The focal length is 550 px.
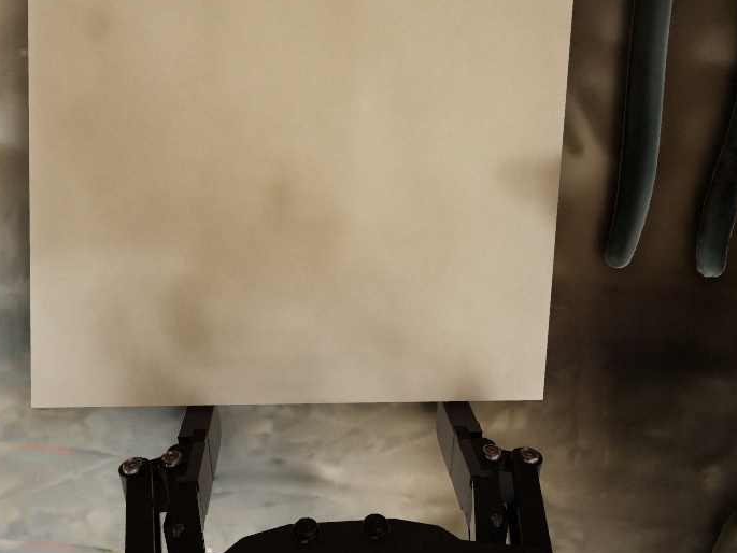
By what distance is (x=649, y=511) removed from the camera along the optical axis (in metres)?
0.205

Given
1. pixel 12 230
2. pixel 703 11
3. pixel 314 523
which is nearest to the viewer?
pixel 314 523

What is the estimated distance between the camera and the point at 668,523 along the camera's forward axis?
20.6 centimetres

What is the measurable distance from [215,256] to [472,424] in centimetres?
9.0

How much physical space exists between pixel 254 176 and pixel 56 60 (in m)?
0.063

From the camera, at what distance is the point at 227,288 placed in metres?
0.159

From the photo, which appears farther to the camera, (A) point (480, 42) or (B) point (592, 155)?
(B) point (592, 155)

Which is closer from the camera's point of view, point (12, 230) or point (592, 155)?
point (12, 230)

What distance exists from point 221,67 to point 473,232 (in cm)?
8.7

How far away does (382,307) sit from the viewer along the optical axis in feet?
0.542

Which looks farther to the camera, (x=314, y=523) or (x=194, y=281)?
(x=194, y=281)

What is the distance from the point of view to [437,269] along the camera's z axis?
0.166 metres

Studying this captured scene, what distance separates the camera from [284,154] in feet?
0.515

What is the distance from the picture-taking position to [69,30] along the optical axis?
14.6 centimetres

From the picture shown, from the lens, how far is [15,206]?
16.7 centimetres

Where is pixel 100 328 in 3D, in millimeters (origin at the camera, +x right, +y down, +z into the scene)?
(-78, 15, 155)

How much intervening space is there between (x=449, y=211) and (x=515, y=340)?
1.75 inches

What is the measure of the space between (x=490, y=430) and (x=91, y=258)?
5.51 inches

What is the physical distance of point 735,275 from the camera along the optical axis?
20.0 cm

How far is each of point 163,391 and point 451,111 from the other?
118 millimetres

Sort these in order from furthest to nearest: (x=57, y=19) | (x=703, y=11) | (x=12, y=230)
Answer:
(x=703, y=11) → (x=12, y=230) → (x=57, y=19)

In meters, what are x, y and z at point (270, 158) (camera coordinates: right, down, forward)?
(-0.028, -0.034, 0.157)

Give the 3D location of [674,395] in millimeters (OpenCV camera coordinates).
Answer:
(106, 41, 201)
